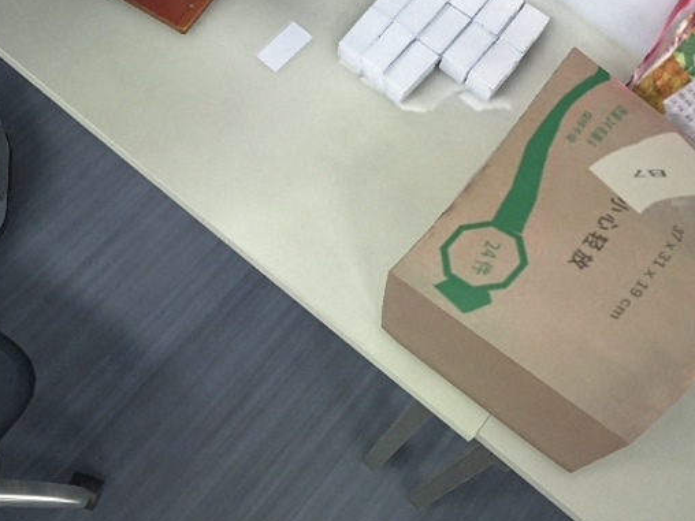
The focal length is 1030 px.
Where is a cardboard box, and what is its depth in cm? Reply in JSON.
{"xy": [531, 272], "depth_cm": 109.0}
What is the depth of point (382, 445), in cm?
172.3
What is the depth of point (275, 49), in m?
1.401
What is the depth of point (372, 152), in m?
1.360
